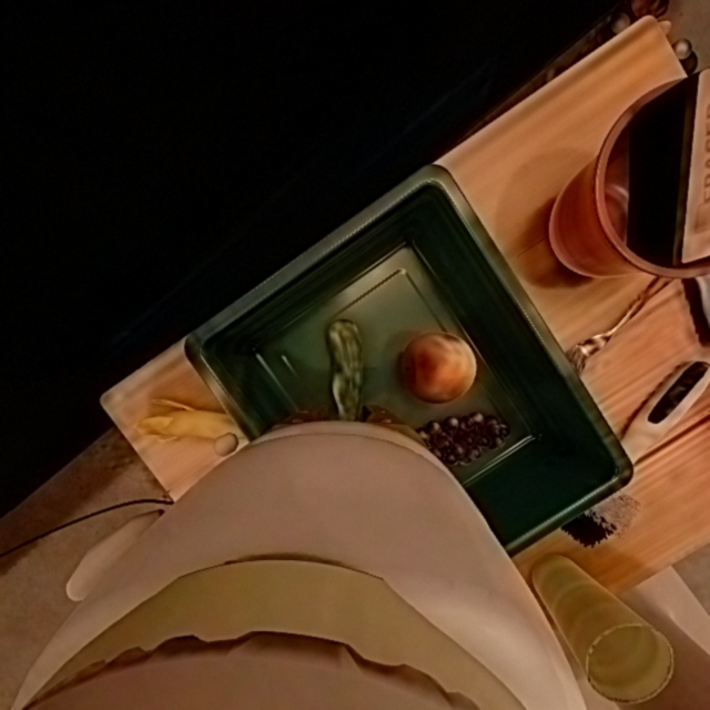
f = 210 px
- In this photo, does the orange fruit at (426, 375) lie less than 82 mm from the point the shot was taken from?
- No
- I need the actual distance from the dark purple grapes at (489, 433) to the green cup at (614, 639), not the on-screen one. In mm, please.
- 266 mm
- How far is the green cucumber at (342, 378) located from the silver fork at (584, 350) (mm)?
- 297 mm
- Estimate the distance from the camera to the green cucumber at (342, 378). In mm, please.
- 226 mm
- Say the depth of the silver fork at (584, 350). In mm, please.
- 258 mm
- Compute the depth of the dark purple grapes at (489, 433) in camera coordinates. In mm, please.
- 238 mm
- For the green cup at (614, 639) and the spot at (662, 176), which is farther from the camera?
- The green cup at (614, 639)
